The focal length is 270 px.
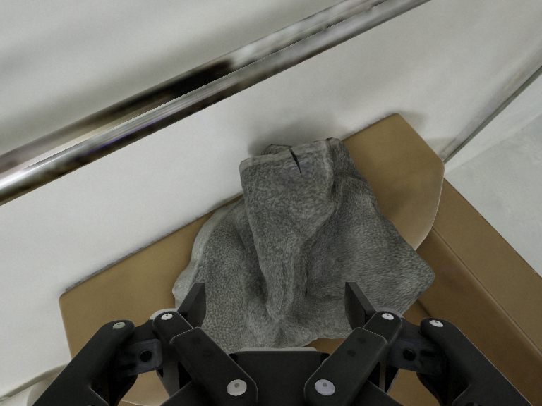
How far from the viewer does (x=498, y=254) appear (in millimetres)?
480

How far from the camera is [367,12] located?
0.424 ft

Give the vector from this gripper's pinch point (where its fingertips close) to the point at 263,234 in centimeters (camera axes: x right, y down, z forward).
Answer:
(-1.0, -2.6, 8.0)

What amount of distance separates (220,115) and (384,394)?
0.743ft

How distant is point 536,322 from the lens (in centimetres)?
43.7

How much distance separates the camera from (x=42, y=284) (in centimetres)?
32.1

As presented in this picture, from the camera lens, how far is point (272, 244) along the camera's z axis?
0.260 metres

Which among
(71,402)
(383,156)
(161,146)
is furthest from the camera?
(383,156)

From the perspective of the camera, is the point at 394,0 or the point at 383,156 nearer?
the point at 394,0

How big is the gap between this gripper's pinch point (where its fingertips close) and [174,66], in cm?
16.5

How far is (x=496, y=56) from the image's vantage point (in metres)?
0.463

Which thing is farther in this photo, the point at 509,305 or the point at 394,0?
the point at 509,305

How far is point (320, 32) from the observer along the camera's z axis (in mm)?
125

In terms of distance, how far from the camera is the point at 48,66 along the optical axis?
5.80 inches

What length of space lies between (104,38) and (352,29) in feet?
0.439

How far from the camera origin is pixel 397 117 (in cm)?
42.2

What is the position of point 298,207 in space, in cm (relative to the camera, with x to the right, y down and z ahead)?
(2.7, 0.4, 26.3)

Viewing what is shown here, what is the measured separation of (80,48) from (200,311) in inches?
6.33

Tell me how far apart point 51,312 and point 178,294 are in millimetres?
235

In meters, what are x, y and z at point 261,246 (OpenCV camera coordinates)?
(-0.009, 0.043, 0.264)

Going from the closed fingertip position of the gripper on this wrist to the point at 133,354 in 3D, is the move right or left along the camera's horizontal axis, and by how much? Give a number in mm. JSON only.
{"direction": "left", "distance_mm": 60}

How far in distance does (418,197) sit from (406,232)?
0.207 feet

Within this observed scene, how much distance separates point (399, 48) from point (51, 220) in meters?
0.393

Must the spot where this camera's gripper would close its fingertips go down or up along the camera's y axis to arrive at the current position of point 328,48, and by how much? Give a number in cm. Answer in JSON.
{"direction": "up", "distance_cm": 13.4}

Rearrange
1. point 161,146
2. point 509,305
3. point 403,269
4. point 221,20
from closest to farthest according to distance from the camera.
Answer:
point 221,20, point 161,146, point 403,269, point 509,305

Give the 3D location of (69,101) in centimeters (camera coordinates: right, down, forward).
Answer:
(-12.6, -6.3, 16.8)

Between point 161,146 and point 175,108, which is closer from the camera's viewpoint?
point 175,108
